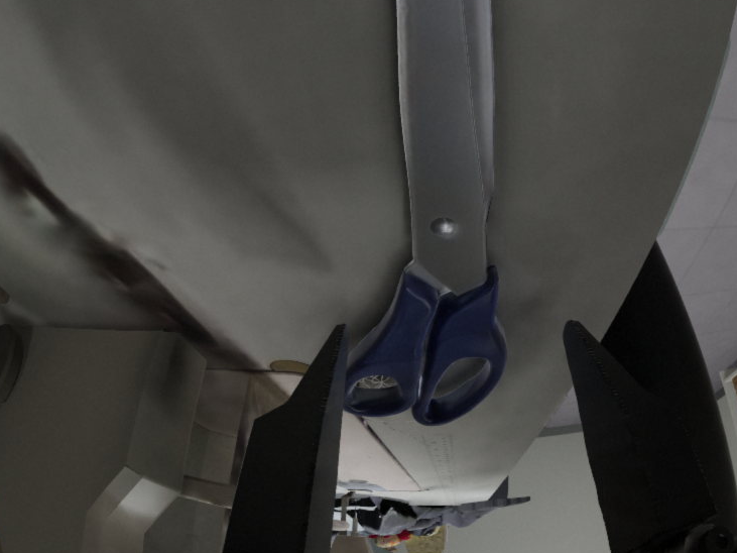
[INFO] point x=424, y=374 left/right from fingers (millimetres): 7 to the left
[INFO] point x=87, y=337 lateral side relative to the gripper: left
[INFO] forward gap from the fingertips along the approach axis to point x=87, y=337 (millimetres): 20
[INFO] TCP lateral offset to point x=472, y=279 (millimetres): 3 to the right
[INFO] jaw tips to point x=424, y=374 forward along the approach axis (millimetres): 15
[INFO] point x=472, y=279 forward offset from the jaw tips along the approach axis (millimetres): 6
